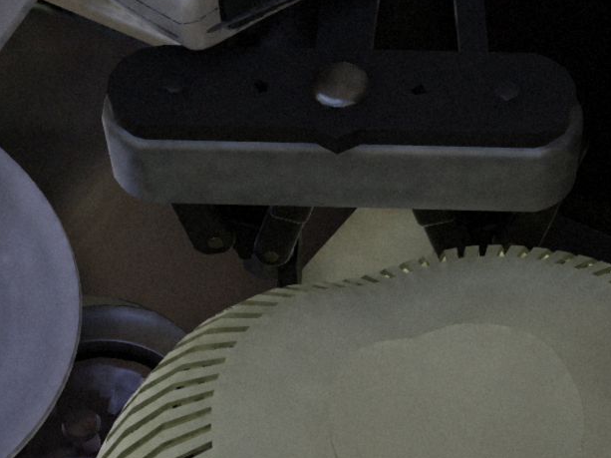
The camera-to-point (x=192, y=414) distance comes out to 51.9 centimeters.
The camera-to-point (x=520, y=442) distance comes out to 49.9 centimeters.
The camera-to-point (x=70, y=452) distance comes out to 66.1 centimeters.
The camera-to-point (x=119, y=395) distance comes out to 67.8 centimeters.
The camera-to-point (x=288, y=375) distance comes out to 51.4 centimeters.
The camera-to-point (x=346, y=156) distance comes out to 47.5 centimeters.
